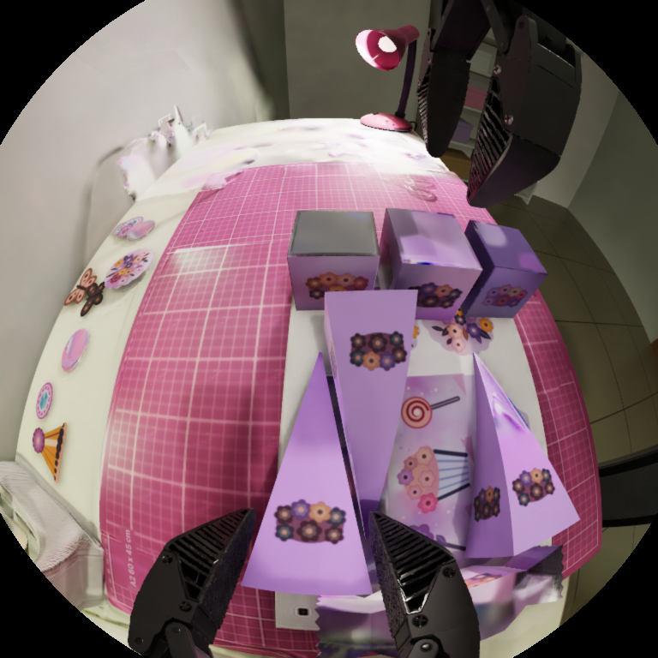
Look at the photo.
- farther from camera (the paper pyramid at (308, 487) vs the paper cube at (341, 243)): paper cube
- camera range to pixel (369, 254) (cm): 16.2
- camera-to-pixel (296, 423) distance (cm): 14.1
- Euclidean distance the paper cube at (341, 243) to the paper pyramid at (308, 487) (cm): 14.7
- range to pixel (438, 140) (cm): 13.6
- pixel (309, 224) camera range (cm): 17.9
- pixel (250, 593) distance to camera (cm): 10.0
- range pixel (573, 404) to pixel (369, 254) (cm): 24.1
